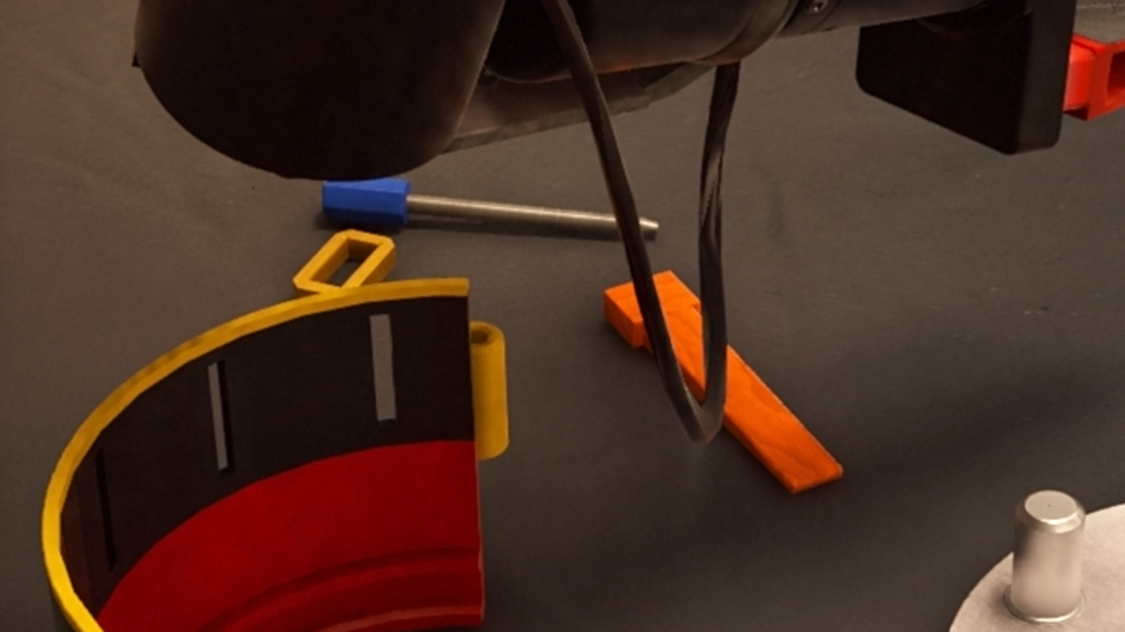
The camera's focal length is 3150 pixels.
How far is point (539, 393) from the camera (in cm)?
76.0
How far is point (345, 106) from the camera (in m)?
0.55
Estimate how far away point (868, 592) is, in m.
0.69
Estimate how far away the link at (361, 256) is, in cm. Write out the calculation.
True size ≈ 2.4 cm
Edge pixels: (303, 268), (395, 250)
Size in the image = √((395 − 303)² + (268 − 250)²) = 94 px
Depth = focal length × true size ÷ size in the image = 3150 × 2.4 ÷ 94 = 80.4 cm
